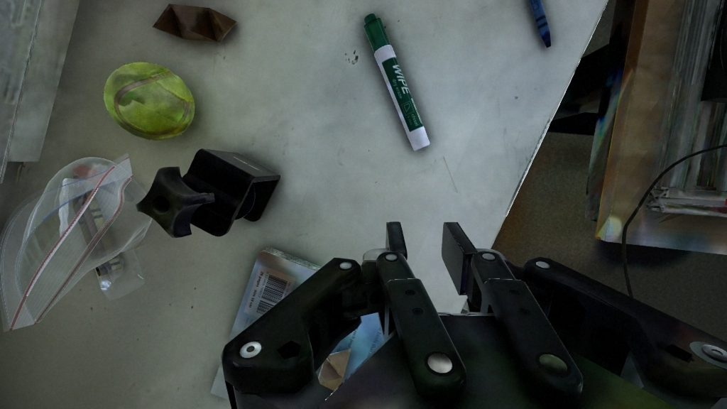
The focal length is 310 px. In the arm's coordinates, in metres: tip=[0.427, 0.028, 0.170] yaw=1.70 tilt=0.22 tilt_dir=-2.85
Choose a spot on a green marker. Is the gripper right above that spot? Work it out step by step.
Green marker: at (416, 130)
Where the gripper would land: (402, 208)
Error right in the picture ≈ 0.010 m
Error up in the picture ≈ 0.071 m
Picture right, in the arm's axes = (cos(yaw), sin(yaw)) = (cos(1.70), sin(1.70)) = (-0.129, 0.992)
Picture up, in the arm's axes = (-sin(yaw), cos(yaw)) = (-0.992, -0.129)
Move = error right · picture right + error up · picture up = 0.010 · (-0.129, 0.992) + 0.071 · (-0.992, -0.129) = (-0.072, 0.001) m
Target = tip + move = (0.427, 0.028) + (-0.072, 0.001) = (0.355, 0.029) m
Length of the move = √((-0.072)² + 0.001²) = 0.072 m
Lined up (within 0.02 m)? 0.072 ≥ 0.02, so no
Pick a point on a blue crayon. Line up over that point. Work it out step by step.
Blue crayon: at (538, 11)
Where the gripper would land: (402, 208)
Error right in the picture ≈ 0.112 m
Error up in the picture ≈ 0.169 m
Picture right, in the arm's axes = (cos(yaw), sin(yaw)) = (cos(1.70), sin(1.70)) = (-0.129, 0.992)
Picture up, in the arm's axes = (-sin(yaw), cos(yaw)) = (-0.992, -0.129)
Move = error right · picture right + error up · picture up = 0.112 · (-0.129, 0.992) + 0.169 · (-0.992, -0.129) = (-0.182, 0.089) m
Target = tip + move = (0.427, 0.028) + (-0.182, 0.089) = (0.245, 0.117) m
Length of the move = √((-0.182)² + 0.089²) = 0.203 m
Lined up already (within 0.02 m)? 0.203 ≥ 0.02, so no
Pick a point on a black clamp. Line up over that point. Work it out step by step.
Black clamp: at (219, 191)
Where the gripper would land: (402, 208)
Error right in the picture ≈ -0.140 m
Error up in the picture ≈ 0.021 m
Picture right, in the arm's axes = (cos(yaw), sin(yaw)) = (cos(1.70), sin(1.70)) = (-0.129, 0.992)
Picture up, in the arm's axes = (-sin(yaw), cos(yaw)) = (-0.992, -0.129)
Move = error right · picture right + error up · picture up = -0.140 · (-0.129, 0.992) + 0.021 · (-0.992, -0.129) = (-0.003, -0.142) m
Target = tip + move = (0.427, 0.028) + (-0.003, -0.142) = (0.424, -0.114) m
Length of the move = √((-0.003)² + (-0.142)²) = 0.142 m
Lined up already (within 0.02 m)? 0.142 ≥ 0.02, so no
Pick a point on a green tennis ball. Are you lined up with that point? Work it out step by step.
Green tennis ball: at (138, 104)
Where the gripper would land: (402, 208)
Error right in the picture ≈ -0.205 m
Error up in the picture ≈ 0.087 m
Picture right, in the arm's axes = (cos(yaw), sin(yaw)) = (cos(1.70), sin(1.70)) = (-0.129, 0.992)
Picture up, in the arm's axes = (-sin(yaw), cos(yaw)) = (-0.992, -0.129)
Move = error right · picture right + error up · picture up = -0.205 · (-0.129, 0.992) + 0.087 · (-0.992, -0.129) = (-0.060, -0.215) m
Target = tip + move = (0.427, 0.028) + (-0.060, -0.215) = (0.367, -0.187) m
Length of the move = √((-0.060)² + (-0.215)²) = 0.223 m
Lined up (within 0.02 m)? 0.223 ≥ 0.02, so no
